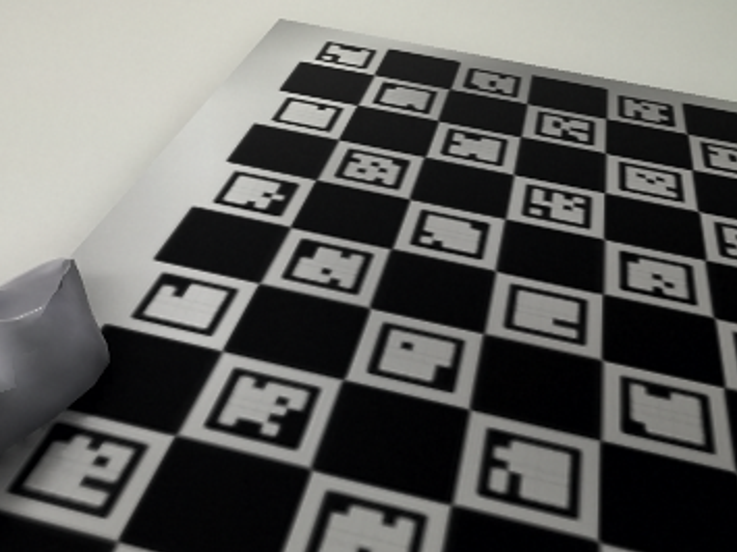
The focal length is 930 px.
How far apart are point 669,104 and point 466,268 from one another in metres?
0.106

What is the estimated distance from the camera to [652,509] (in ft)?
0.430

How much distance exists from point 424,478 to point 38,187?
0.108 m

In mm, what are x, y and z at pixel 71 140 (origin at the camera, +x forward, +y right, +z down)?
(210, -68, -31)

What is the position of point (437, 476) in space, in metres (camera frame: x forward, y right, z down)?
(0.131, 0.010, 0.028)

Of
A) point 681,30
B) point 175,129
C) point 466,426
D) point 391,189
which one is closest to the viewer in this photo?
point 466,426

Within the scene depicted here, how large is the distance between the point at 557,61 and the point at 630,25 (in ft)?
0.164

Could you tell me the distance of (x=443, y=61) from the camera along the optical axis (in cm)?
25.8

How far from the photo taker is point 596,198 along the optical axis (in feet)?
0.668

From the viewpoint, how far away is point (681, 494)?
134mm

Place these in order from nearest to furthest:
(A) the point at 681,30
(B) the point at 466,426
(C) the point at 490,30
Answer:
(B) the point at 466,426, (C) the point at 490,30, (A) the point at 681,30

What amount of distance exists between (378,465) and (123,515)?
36mm

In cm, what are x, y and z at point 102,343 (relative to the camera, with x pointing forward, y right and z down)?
(14.1, -4.1, 1.0)

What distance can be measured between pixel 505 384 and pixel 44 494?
72 millimetres

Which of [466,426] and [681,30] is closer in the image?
[466,426]

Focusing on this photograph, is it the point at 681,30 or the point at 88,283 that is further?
the point at 681,30

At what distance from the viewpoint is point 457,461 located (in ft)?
0.440

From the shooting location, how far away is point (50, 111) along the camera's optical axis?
220mm

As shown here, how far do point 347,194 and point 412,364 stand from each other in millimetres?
54

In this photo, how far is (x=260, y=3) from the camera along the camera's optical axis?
0.296 metres

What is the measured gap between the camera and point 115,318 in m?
0.151

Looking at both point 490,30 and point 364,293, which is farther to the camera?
point 490,30

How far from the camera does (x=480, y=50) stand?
0.283 meters
